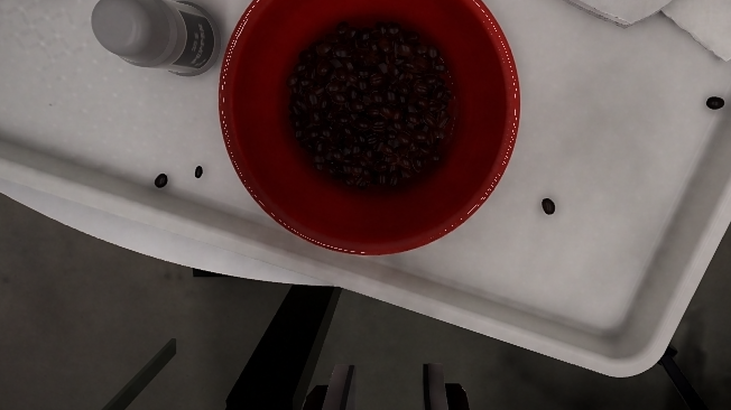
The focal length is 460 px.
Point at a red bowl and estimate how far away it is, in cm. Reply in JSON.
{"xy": [295, 188], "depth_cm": 27.7}
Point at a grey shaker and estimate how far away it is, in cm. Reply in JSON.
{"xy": [116, 18], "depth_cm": 22.0}
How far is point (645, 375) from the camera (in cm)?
115.5
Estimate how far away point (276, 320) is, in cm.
72.3
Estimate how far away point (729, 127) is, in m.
0.29
